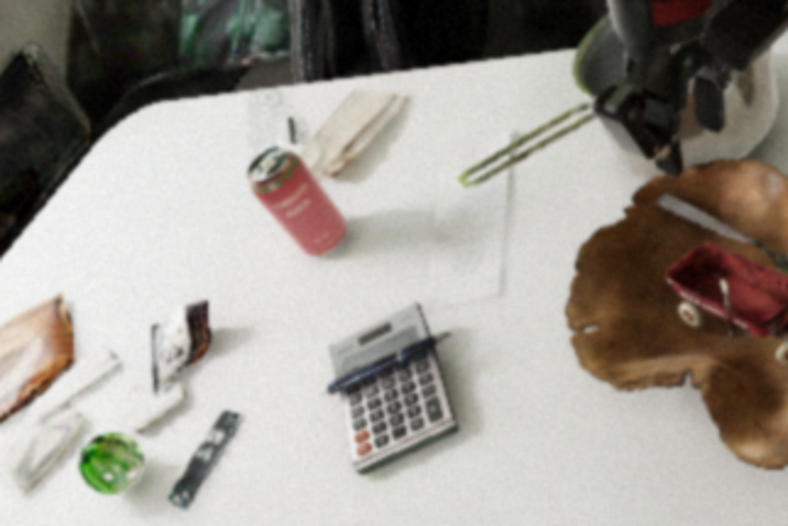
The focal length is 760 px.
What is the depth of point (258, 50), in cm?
180.0
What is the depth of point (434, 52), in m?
1.21
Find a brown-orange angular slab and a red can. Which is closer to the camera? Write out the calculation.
Brown-orange angular slab: pixel (25, 343), depth ≈ 105.4 cm
Red can: pixel (282, 179), depth ≈ 81.4 cm
Comparison: 81.4 < 105.4
Answer: red can
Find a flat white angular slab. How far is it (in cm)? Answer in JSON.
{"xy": [18, 451], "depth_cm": 92.2}
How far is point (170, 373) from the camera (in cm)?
87.4
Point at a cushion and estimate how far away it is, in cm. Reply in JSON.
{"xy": [250, 8], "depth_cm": 169.3}
